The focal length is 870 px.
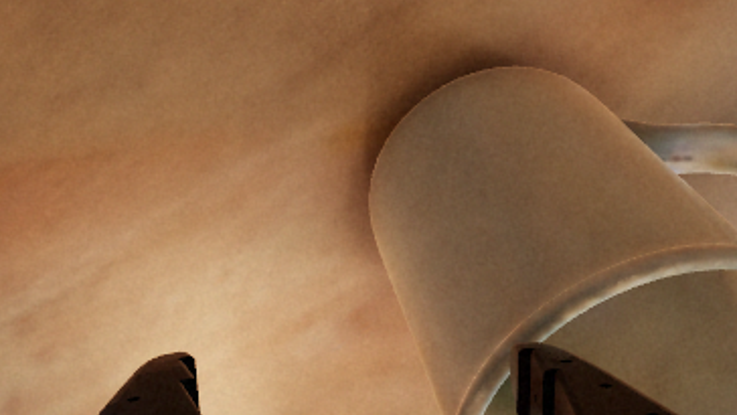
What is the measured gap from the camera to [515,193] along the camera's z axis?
17.7 centimetres

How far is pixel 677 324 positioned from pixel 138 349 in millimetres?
148

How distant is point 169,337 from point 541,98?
12.6 centimetres

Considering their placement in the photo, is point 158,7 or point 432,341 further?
point 158,7

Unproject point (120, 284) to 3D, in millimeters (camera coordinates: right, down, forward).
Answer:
(-68, 21, 239)

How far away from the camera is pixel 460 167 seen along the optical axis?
19.3cm

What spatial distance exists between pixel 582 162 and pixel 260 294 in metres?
0.110

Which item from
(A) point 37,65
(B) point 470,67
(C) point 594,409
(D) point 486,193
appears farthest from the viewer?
(B) point 470,67

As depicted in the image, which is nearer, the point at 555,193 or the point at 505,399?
the point at 555,193

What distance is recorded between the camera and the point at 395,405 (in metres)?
0.289

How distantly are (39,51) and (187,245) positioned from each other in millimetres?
64

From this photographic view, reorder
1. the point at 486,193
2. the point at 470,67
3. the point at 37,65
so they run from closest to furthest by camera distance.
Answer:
the point at 486,193
the point at 37,65
the point at 470,67

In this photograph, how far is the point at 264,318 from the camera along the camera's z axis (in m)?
0.256

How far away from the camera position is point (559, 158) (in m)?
0.181

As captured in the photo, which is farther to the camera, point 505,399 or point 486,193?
point 505,399

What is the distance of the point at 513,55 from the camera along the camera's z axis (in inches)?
8.98

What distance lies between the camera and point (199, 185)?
0.228 metres

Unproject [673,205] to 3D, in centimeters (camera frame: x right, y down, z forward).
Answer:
(5.8, 0.0, 16.6)

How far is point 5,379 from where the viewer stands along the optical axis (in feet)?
0.811

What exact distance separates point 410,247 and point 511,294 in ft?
0.140

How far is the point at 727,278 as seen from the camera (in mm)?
192

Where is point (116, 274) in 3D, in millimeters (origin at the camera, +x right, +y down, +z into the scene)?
(-68, 18, 237)

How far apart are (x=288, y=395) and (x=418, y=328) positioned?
0.098 metres
